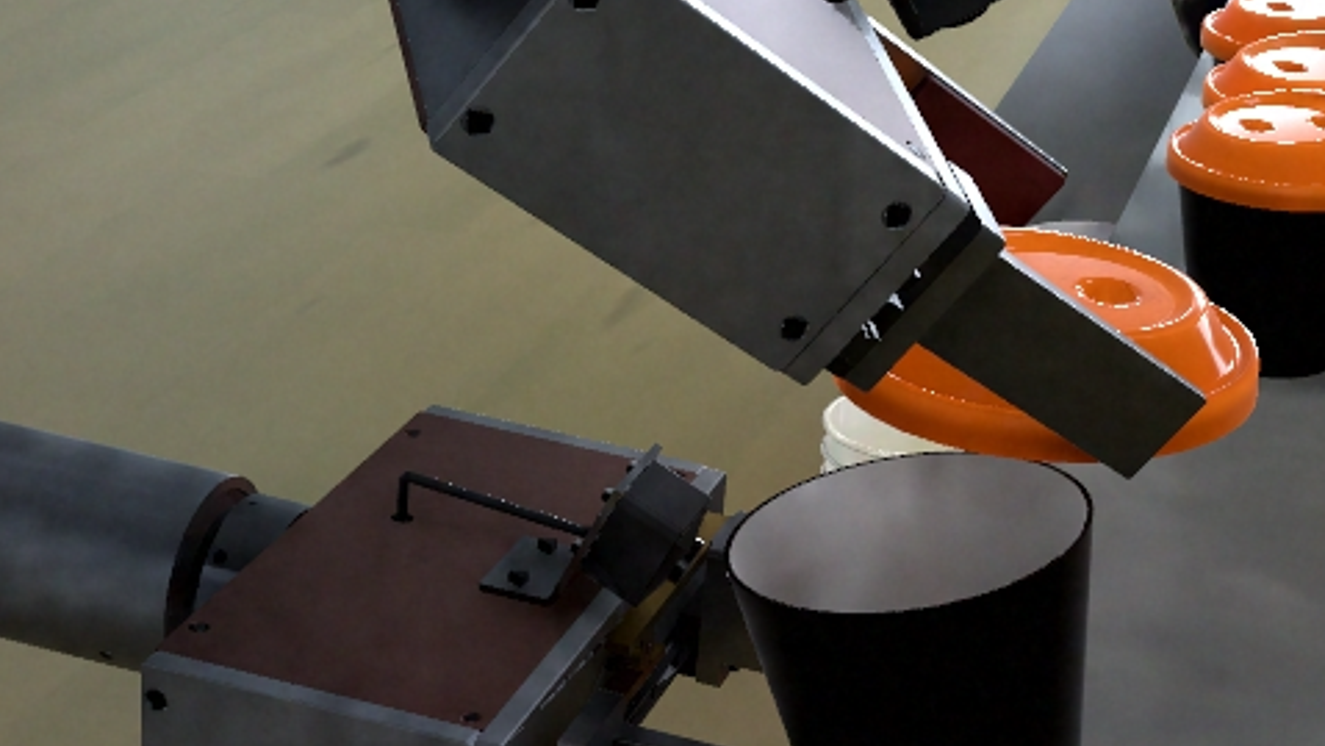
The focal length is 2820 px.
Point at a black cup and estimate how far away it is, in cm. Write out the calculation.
Position in the image: (929, 664)
Edge pixels: (762, 666), (1083, 682)
Apparent span = sqrt((1083 - 762)^2 + (682 - 666)^2) = 321 px
Physical span ≈ 7.0 cm
Depth = focal length * physical span / apparent span = 2820 * 7.0 / 321 = 61.5 cm
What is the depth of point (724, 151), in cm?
45.6
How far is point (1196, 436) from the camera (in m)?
0.56
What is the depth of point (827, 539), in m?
0.66
